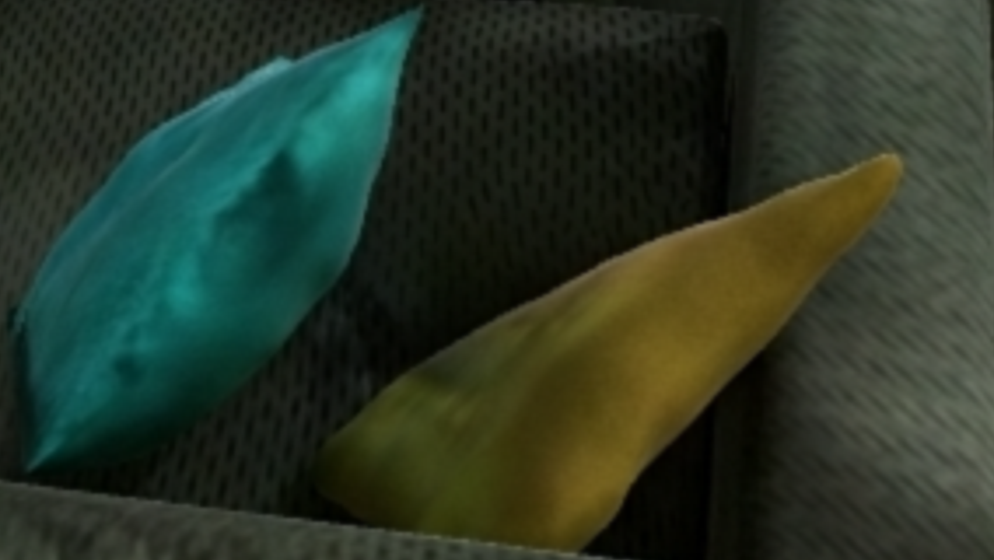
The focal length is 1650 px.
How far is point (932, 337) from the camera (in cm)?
78.1
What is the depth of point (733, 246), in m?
0.735
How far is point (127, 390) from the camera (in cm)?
78.7
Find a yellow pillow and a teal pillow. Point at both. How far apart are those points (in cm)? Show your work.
Yellow pillow: pixel (652, 334), depth ~ 71.6 cm
Teal pillow: pixel (141, 288), depth ~ 80.5 cm
Offset in the image plane ~ 23.5 cm
Depth offset = 80.5 - 71.6 = 8.9 cm
Straight-line distance = sqrt(offset in the image plane**2 + depth offset**2) = sqrt(23.5**2 + 8.9**2) = 25.1 cm
